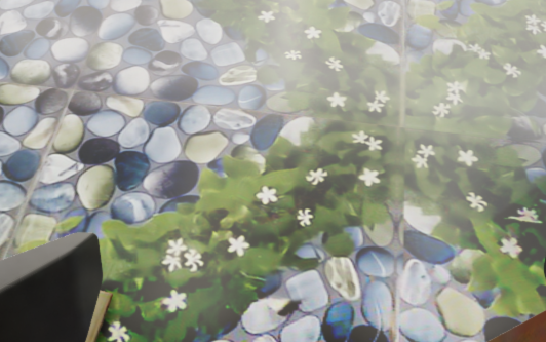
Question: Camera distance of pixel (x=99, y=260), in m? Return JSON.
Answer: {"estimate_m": 0.108}

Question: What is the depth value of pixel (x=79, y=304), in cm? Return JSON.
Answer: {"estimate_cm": 9.6}

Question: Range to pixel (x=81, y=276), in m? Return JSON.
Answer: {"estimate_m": 0.097}

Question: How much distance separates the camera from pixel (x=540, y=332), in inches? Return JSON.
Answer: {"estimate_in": 16.7}

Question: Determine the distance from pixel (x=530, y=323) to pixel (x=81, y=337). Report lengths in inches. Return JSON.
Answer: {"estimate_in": 17.0}

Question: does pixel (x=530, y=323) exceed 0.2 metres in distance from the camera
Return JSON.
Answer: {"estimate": true}

